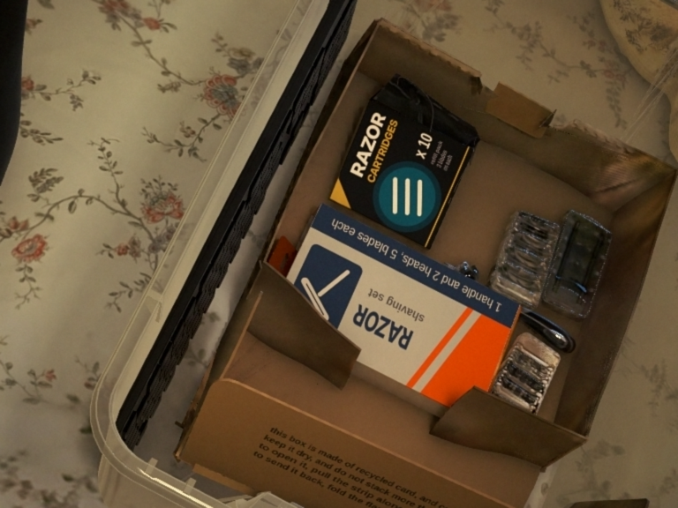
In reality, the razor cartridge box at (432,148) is ten centimetres wide.
